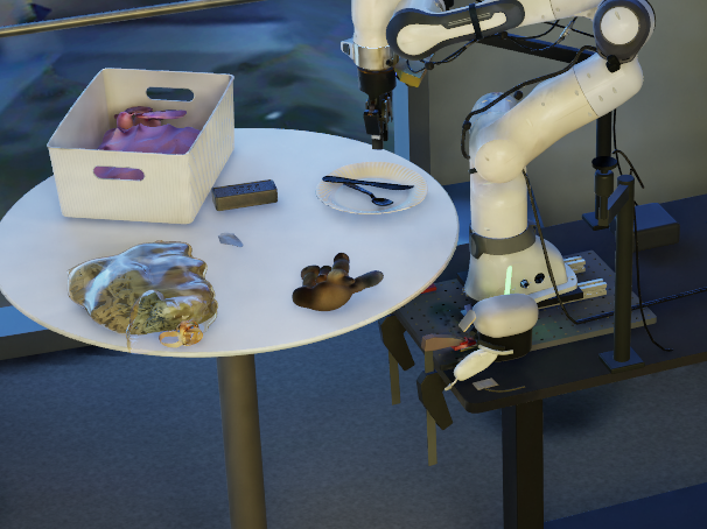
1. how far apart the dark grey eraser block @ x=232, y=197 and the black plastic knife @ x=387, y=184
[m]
~0.31 m
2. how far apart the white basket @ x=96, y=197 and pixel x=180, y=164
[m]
~0.20 m
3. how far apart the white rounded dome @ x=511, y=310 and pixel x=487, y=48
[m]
~1.96 m
